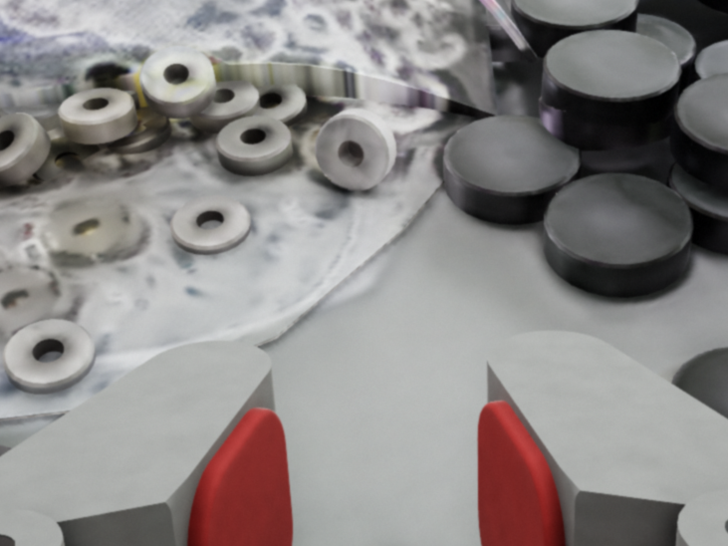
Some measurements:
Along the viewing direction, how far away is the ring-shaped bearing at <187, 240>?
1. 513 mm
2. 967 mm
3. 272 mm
3
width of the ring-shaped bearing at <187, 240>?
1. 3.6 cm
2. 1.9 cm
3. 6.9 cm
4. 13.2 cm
2
